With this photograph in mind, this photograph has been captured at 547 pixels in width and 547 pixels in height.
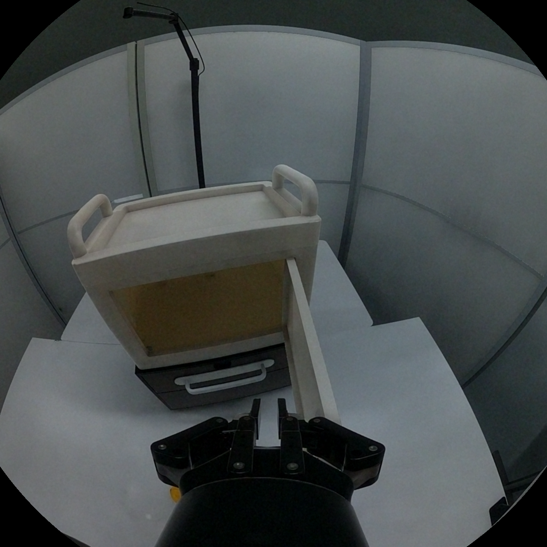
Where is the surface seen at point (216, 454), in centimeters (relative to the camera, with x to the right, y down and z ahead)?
(-3.8, 12.2, 11.9)

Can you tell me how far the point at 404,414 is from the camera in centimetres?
46.5

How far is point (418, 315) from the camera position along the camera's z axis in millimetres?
1007

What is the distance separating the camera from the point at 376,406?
49.6 cm

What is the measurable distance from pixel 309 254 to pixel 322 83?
90.4cm

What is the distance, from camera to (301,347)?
0.265m

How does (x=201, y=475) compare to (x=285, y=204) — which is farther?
(x=285, y=204)

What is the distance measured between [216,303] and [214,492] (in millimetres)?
434

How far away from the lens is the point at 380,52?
1.943ft

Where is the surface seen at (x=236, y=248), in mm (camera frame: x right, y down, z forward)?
(-46, -31, 279)

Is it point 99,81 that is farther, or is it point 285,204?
point 99,81

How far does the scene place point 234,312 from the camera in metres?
0.453

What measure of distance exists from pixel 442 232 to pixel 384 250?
331 mm

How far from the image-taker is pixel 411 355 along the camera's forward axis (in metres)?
0.613

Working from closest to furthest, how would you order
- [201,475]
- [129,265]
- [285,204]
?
1. [201,475]
2. [129,265]
3. [285,204]

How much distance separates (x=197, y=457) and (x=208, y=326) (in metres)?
0.322

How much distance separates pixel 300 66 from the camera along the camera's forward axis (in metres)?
0.680

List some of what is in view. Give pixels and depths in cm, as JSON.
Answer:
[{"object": "dark brown drawer cabinet", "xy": [188, 393], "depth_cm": 44.6}, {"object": "cream white cabinet", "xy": [257, 240], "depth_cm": 28.2}]
